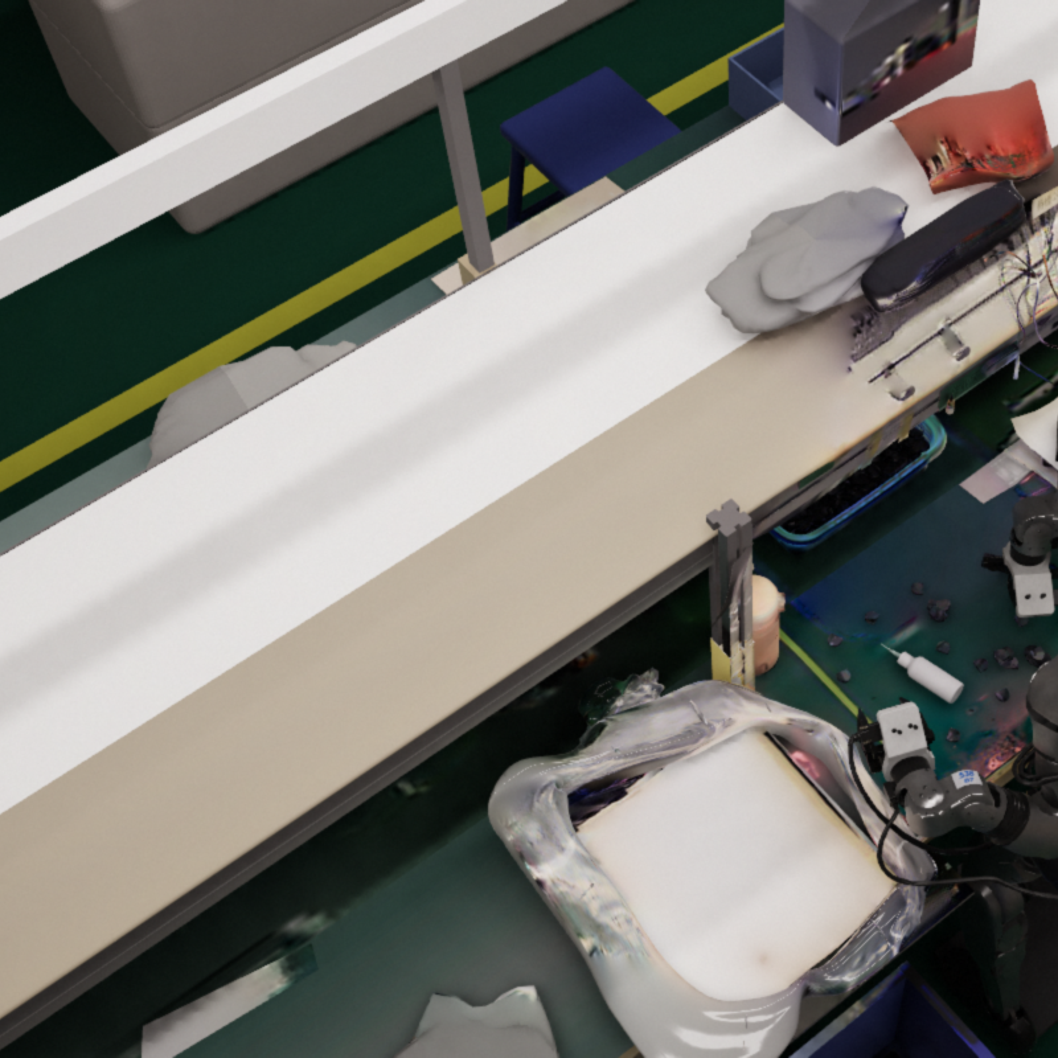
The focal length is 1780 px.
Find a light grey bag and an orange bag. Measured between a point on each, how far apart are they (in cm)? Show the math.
Light grey bag: pixel (774, 274), depth ≈ 219.3 cm
Orange bag: pixel (962, 139), depth ≈ 232.7 cm
Gap across the image ≈ 31.7 cm
Depth gap = 232.7 - 219.3 = 13.4 cm
Total distance = sqrt(gap across the image^2 + depth gap^2) = sqrt(31.7^2 + 13.4^2) = 34.4 cm
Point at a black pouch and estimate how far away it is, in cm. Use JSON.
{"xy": [948, 244], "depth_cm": 223.9}
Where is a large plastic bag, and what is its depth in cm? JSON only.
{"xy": [675, 730], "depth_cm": 225.7}
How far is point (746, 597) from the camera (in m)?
2.20
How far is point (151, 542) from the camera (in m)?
2.08
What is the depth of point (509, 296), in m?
2.29
